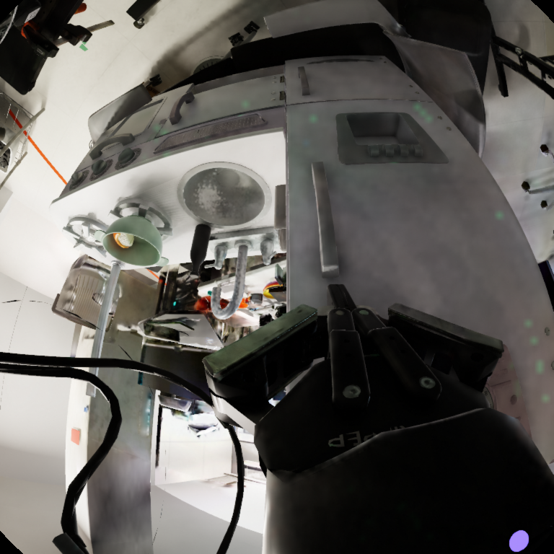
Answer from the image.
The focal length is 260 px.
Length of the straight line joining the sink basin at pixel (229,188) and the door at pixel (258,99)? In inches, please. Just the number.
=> 7.0
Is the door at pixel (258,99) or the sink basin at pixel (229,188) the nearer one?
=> door
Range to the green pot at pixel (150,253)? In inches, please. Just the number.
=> 18.9
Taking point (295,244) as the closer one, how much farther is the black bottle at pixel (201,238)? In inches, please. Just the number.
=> 9.6
